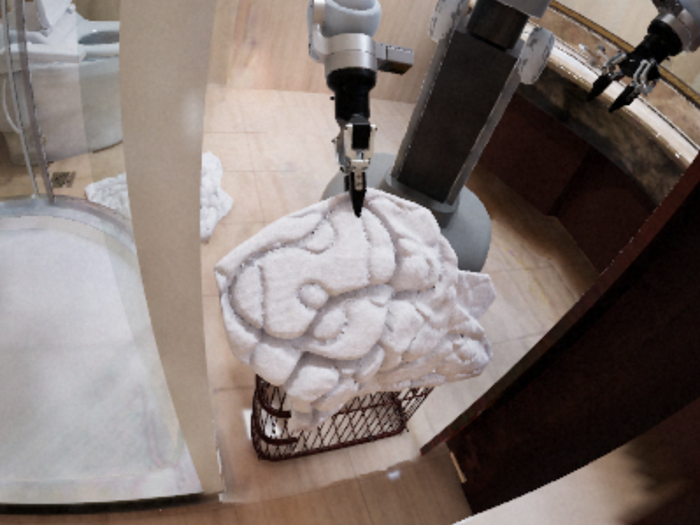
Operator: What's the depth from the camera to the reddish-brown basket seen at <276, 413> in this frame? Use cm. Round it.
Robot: 72
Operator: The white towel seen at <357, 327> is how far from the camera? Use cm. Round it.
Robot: 55
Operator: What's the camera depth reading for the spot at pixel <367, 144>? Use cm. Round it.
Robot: 53
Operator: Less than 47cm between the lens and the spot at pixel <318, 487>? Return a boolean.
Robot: False
